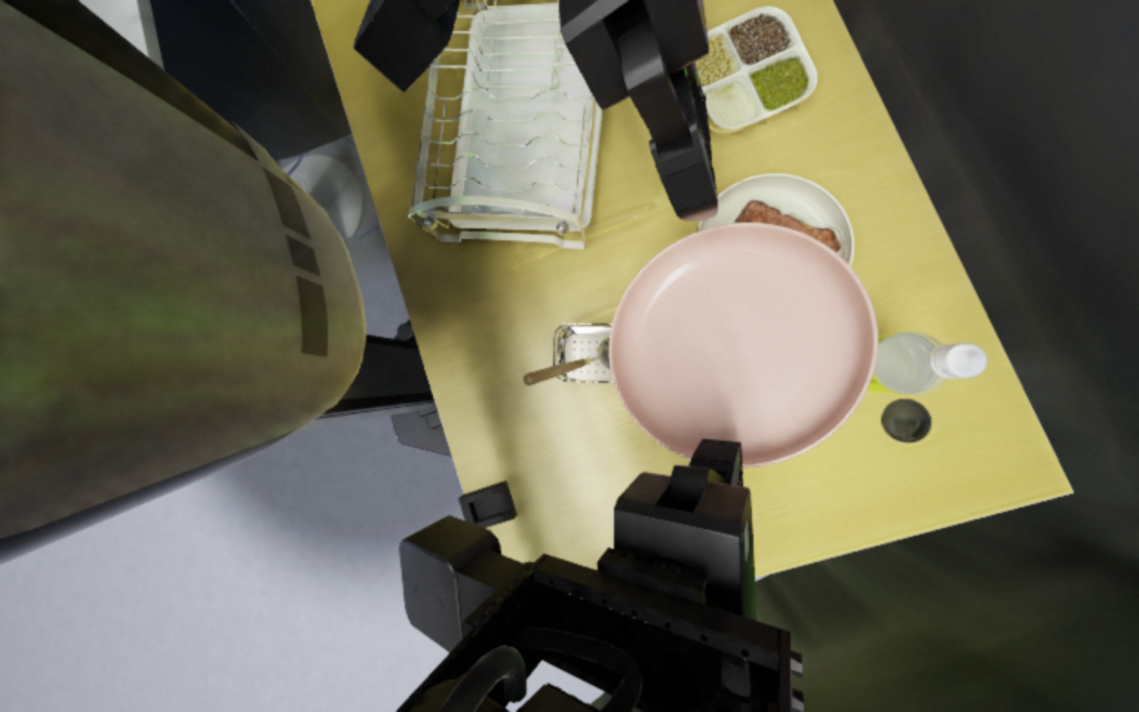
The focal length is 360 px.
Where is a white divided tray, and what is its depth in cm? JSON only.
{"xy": [806, 66], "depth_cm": 52.9}
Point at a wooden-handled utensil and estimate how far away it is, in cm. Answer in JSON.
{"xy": [601, 352], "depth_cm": 53.0}
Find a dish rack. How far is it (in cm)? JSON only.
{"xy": [448, 202], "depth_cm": 46.8}
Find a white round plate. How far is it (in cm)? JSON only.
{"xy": [780, 189], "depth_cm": 52.6}
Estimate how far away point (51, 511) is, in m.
0.132
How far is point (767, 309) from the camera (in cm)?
31.7
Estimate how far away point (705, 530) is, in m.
0.146
